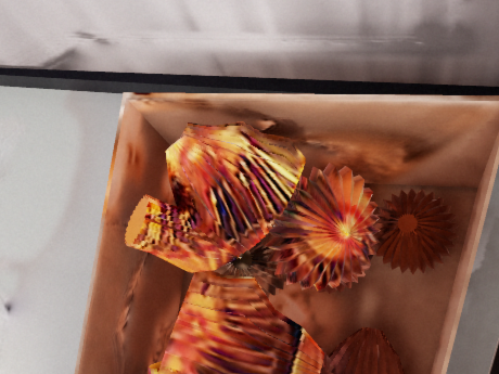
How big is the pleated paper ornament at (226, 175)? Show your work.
Actual size ~ 14.7 cm
Edges: (178, 266), (253, 127)
Size in the image = sqrt((253 - 178)**2 + (266 - 127)**2) = 158 px
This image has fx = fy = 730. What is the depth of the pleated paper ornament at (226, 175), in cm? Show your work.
Depth = focal length * actual size / size in the image = 730 * 14.7 / 158 = 67.9 cm
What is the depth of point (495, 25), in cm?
75.2
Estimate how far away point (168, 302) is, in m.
0.94
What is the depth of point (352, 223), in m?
0.68
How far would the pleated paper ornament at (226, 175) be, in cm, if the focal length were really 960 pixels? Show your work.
Depth = focal length * actual size / size in the image = 960 * 14.7 / 158 = 89.3 cm
